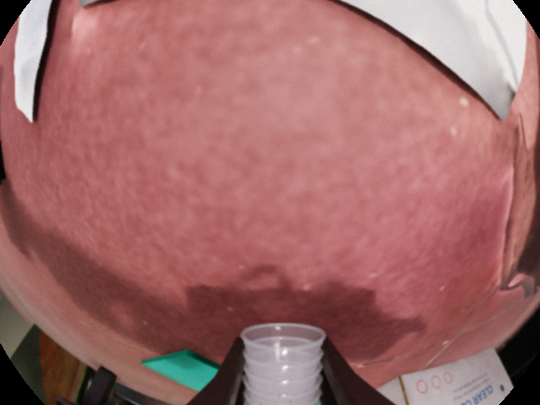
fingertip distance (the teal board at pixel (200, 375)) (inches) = 5.7
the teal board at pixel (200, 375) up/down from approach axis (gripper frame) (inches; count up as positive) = -4.7
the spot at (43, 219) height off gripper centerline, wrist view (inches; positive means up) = 2.3
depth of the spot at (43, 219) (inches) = 3.8
